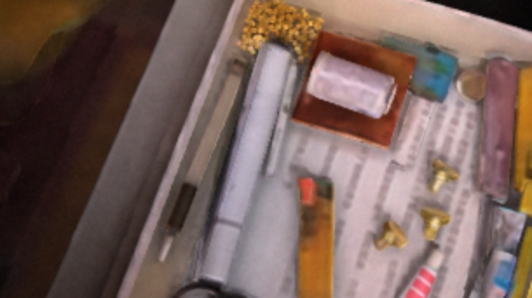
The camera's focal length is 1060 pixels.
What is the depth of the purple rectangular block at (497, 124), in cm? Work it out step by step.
Actual span: about 8.7 cm
Opposite edges: (492, 200), (503, 57)
Span in the image = sqrt((503 - 492)^2 + (200 - 57)^2) = 143 px
Distance = focal length * actual span / span in the image = 1060 * 8.7 / 143 = 64.5 cm
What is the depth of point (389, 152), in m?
0.64
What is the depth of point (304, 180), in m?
0.62
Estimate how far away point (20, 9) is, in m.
0.94
